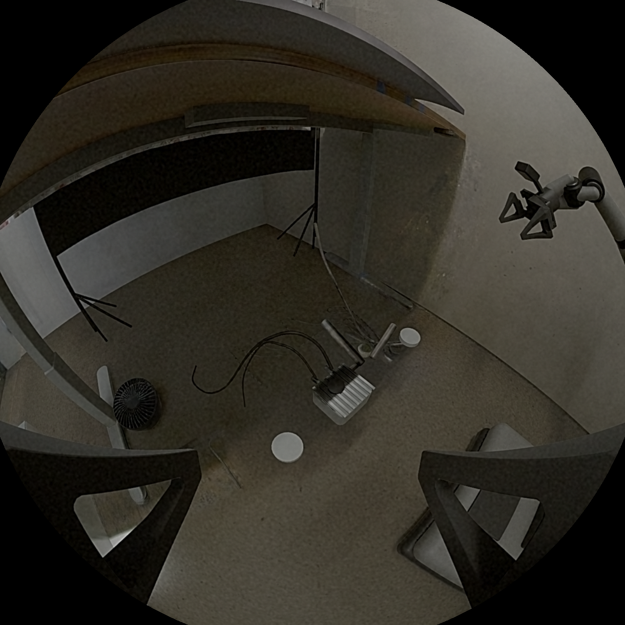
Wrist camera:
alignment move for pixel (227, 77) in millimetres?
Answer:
104 mm left and 360 mm up should do it.
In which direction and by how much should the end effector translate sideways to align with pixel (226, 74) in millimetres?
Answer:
Roughly 101 mm left.
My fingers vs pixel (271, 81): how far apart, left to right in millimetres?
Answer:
Roughly 58 mm left.
